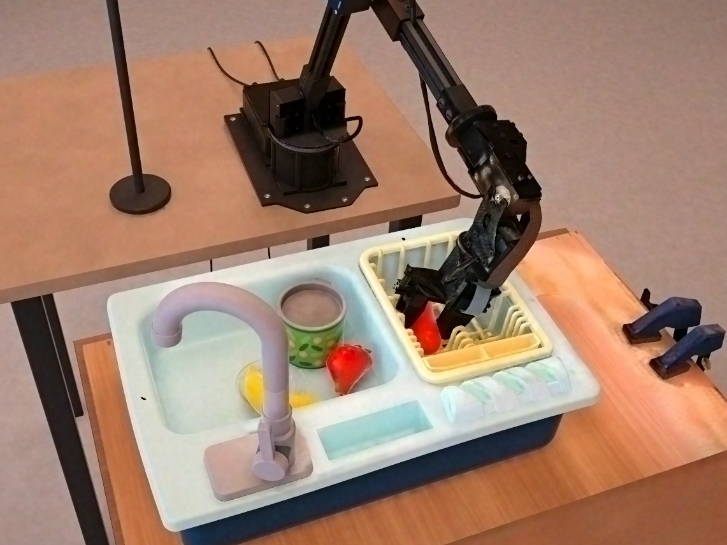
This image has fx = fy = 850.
Query: camera distance: the gray faucet spout near (x=243, y=304) less than the yellow dish rack near (x=489, y=349)?
Result: Yes
Query: camera to the spot at (x=431, y=160) distance pls
Result: Roughly 46.1 inches
Query: Work out how far the red toy strawberry near (x=351, y=357) is from the camera's viewpoint.
Result: Roughly 30.6 inches
Query: Which has the larger depth value, the spot at (x=535, y=421) or the spot at (x=341, y=169)?
Result: The spot at (x=341, y=169)
Query: Could you check which is nearer to the camera, the spot at (x=660, y=339) or the spot at (x=575, y=537)?
Result: The spot at (x=575, y=537)
